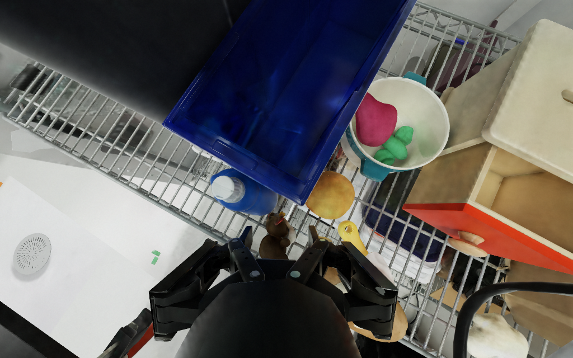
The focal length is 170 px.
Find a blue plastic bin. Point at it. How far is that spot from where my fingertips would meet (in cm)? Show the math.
Where the fingertips would meet: at (280, 232), depth ≈ 20.3 cm
Blue plastic bin: at (307, 99), depth ≈ 27.9 cm
Ahead = object depth - fingertip depth = 27.9 - 20.3 = 7.6 cm
Right of the fingertips ≈ 4.2 cm
Down from the fingertips ≈ -19.8 cm
Total distance = √(ahead² + right² + down²) = √(7.6² + 4.2² + (-19.8)²) = 21.6 cm
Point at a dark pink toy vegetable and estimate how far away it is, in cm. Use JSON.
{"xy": [372, 130], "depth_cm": 22.0}
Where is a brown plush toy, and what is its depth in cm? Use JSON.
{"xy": [267, 248], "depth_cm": 21.0}
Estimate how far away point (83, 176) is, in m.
1.032
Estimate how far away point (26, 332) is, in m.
0.211
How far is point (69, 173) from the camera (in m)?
1.037
